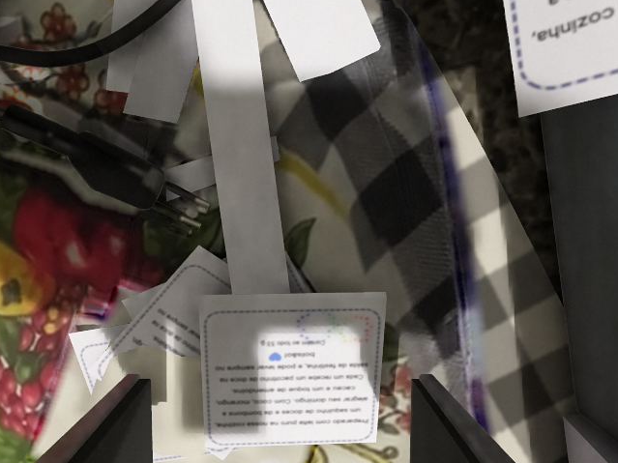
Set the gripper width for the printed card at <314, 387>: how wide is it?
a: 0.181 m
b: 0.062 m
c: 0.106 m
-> b
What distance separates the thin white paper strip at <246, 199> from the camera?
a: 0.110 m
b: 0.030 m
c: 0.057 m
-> a
